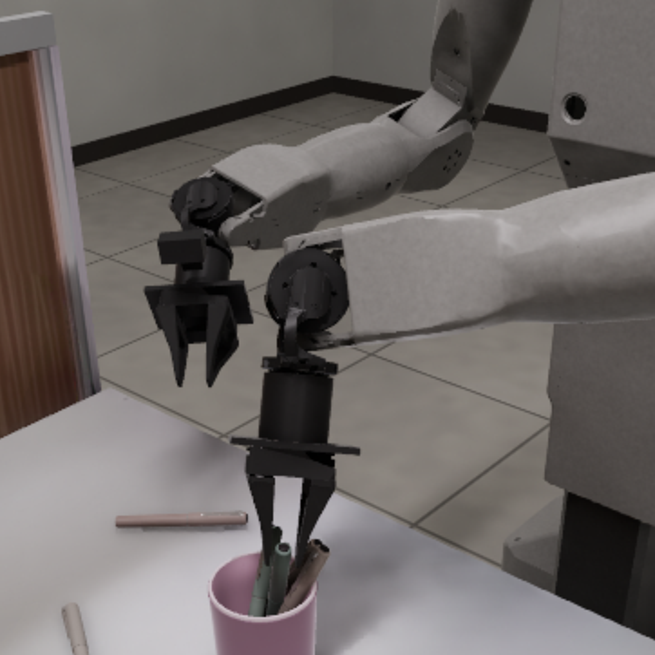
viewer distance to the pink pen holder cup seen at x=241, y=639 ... 86 cm
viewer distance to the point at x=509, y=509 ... 242 cm
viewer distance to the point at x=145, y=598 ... 101 cm
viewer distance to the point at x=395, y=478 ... 254 cm
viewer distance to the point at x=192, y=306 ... 107 cm
